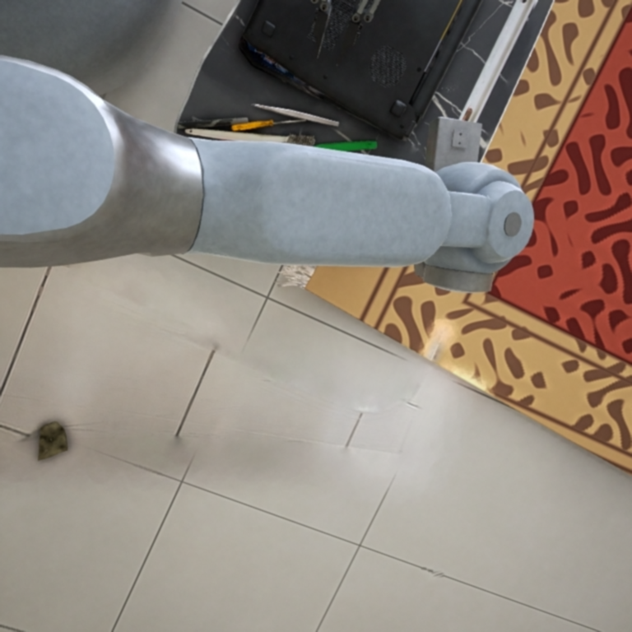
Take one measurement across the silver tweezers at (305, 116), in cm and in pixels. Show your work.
Real size ≈ 11.4 cm
Edges: (255, 105), (338, 124)
Size in pixels = √((338 − 255)² + (124 − 105)²) = 85 px
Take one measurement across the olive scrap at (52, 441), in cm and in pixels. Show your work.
Real size ≈ 4.9 cm
Edges: (39, 441), (66, 441)
Size in pixels = 66 − 39 = 27 px
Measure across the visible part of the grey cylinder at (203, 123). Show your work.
Real size ≈ 9.0 cm
Edges: (177, 125), (247, 120)
Size in pixels = √((247 − 177)² + (125 − 120)²) = 70 px
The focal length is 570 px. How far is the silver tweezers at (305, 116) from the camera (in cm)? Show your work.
Depth = focal length × real size ÷ size in pixels = 570 × 11.4 ÷ 85 = 76.4 cm
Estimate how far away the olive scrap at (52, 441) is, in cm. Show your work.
Depth = focal length × real size ÷ size in pixels = 570 × 4.9 ÷ 27 = 103.4 cm
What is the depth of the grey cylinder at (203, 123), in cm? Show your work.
Depth = focal length × real size ÷ size in pixels = 570 × 9.0 ÷ 70 = 73.3 cm
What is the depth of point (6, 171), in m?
0.238
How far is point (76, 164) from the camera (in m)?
0.253
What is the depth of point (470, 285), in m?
0.459
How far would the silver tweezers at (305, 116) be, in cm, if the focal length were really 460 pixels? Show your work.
Depth = focal length × real size ÷ size in pixels = 460 × 11.4 ÷ 85 = 61.7 cm
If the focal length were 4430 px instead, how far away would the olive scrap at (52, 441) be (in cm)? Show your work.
Depth = focal length × real size ÷ size in pixels = 4430 × 4.9 ÷ 27 = 804.0 cm
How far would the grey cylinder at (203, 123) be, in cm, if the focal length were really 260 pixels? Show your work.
Depth = focal length × real size ÷ size in pixels = 260 × 9.0 ÷ 70 = 33.4 cm
